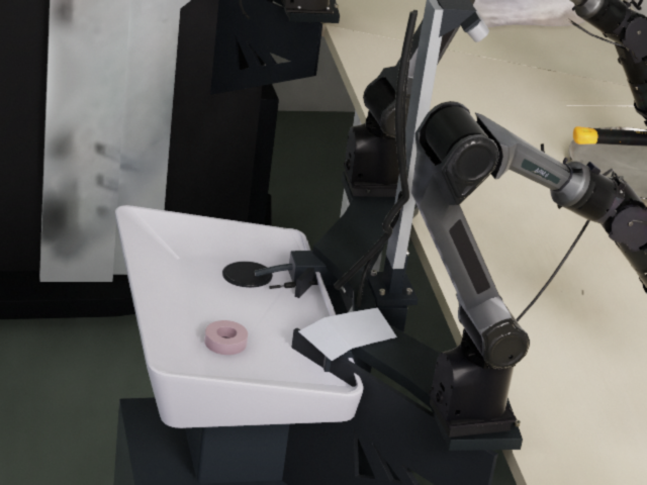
| distance from the hammer near <617, 138> to point <524, 125> | 0.9ft |
| distance from point <586, 114> to point <376, 37> | 1.5ft |
| distance from point <15, 116> to point <488, 283> | 5.4ft |
| distance from point <565, 100> to point <375, 207> | 2.1ft |
| closer to camera (the hammer near <617, 138> vs point <15, 116>) | the hammer near <617, 138> |
